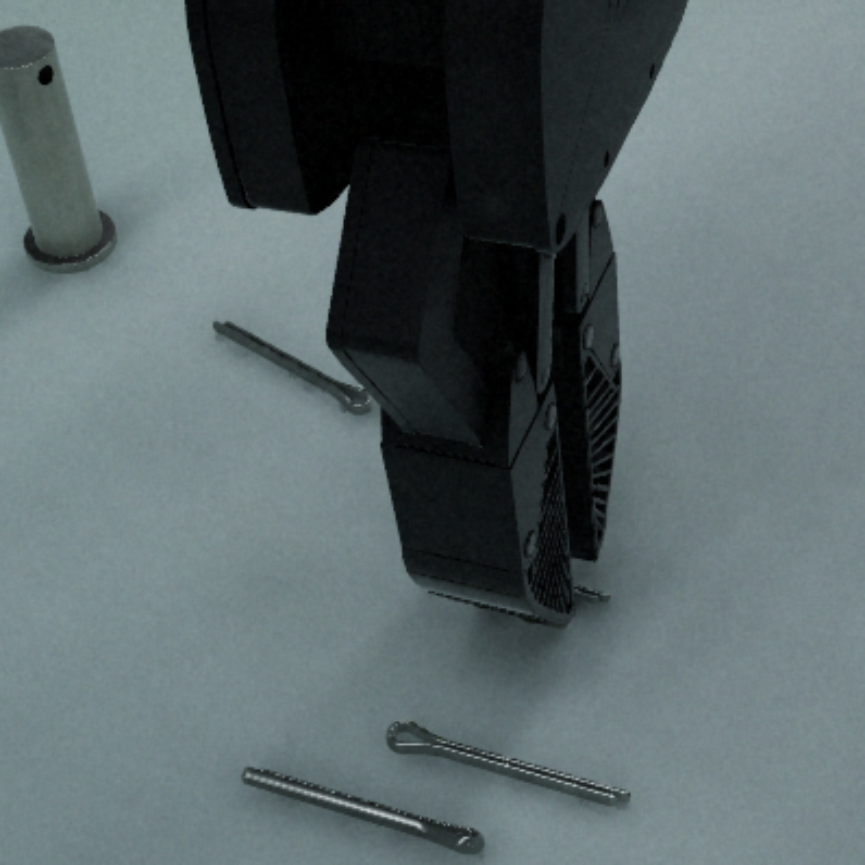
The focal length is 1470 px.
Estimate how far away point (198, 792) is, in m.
0.312
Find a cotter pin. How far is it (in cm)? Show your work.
Position in the image: (346, 805)
Endpoints: (241, 776), (484, 846)
Size in pixels = sqrt((484 - 241)^2 + (846 - 776)^2) = 253 px
Real size: about 5.4 cm
Distance from the camera = focal length * real size / size in pixels = 1470 * 5.4 / 253 = 31.4 cm
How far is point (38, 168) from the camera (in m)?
0.394
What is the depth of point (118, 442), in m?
0.377
